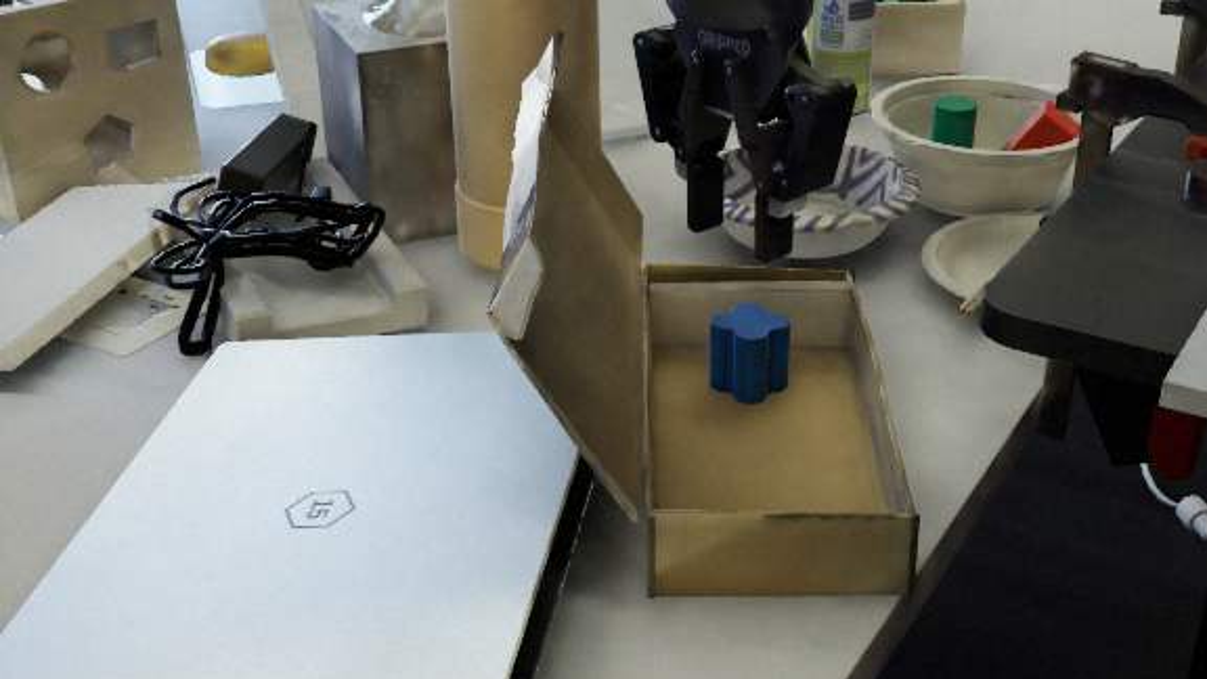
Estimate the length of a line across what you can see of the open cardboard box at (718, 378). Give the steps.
Real size ≈ 30.6 cm
Endpoints: (538, 64), (843, 595)
Size in pixels = √((843 - 538)² + (595 - 64)²) = 612 px
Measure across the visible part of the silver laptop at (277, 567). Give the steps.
Real size ≈ 22.4 cm
Endpoints: (67, 548), (559, 594)
Size in pixels = √((559 - 67)² + (594 - 548)²) = 494 px
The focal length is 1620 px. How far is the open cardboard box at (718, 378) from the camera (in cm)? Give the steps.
Depth = focal length · real size / size in pixels = 1620 · 30.6 / 612 = 81.0 cm
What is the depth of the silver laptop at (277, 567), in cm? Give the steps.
Depth = focal length · real size / size in pixels = 1620 · 22.4 / 494 = 73.5 cm
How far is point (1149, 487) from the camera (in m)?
2.16
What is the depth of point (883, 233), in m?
1.07
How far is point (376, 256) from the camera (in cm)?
97.5
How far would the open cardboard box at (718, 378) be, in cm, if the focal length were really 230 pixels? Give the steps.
Depth = focal length · real size / size in pixels = 230 · 30.6 / 612 = 11.5 cm
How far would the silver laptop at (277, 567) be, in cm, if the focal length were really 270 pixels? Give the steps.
Depth = focal length · real size / size in pixels = 270 · 22.4 / 494 = 12.2 cm
